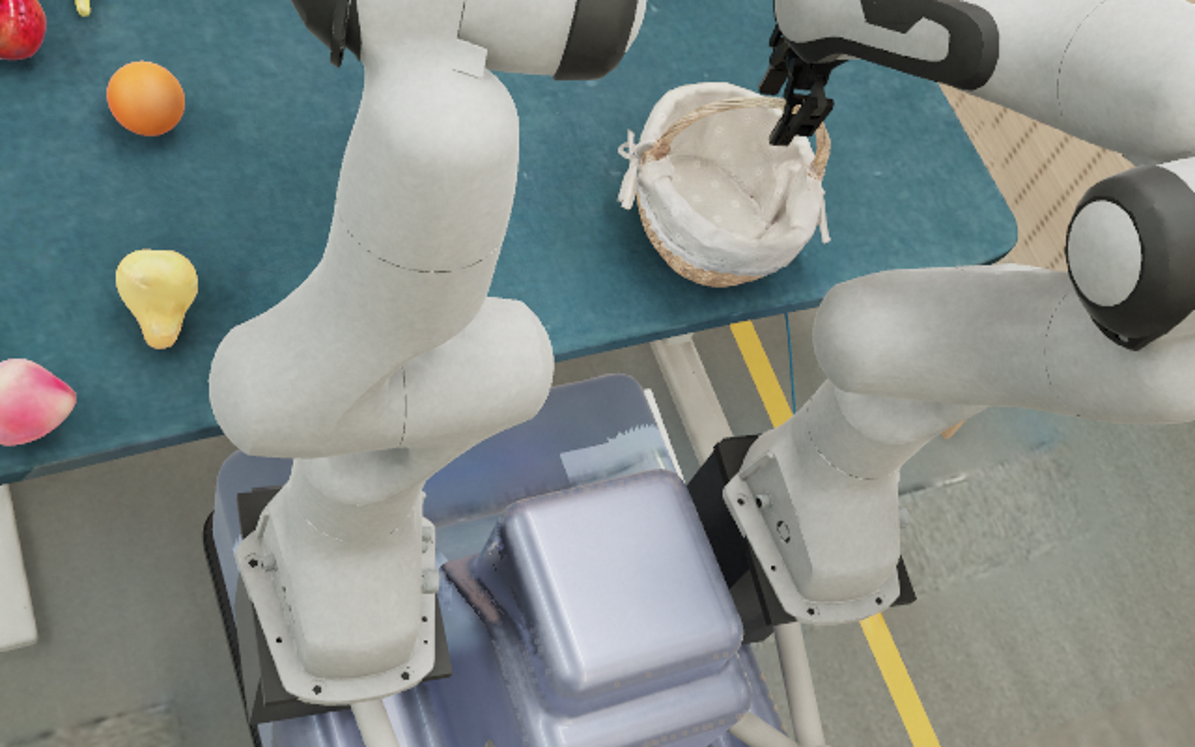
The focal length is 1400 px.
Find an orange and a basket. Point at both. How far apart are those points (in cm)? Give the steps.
Orange: pixel (155, 90), depth: about 144.1 cm
Basket: pixel (742, 230), depth: about 163.7 cm
Difference in the image plane: about 63.7 cm
Depth difference = 163.7 - 144.1 = 19.6 cm
Total distance = sqrt(difference in the image plane^2 + depth difference^2) = sqrt(63.7^2 + 19.6^2) = 66.6 cm
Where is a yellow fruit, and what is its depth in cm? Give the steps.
Location: (155, 305)
Edges: (139, 250), (180, 323)
Size in pixels = sqrt((180 - 139)^2 + (323 - 250)^2) = 84 px
Physical size: about 8.0 cm
Distance from the camera = focal length * physical size / size in pixels = 1400 * 8.0 / 84 = 133.3 cm
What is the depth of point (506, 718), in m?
1.397
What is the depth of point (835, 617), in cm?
142.2
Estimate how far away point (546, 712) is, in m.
1.351
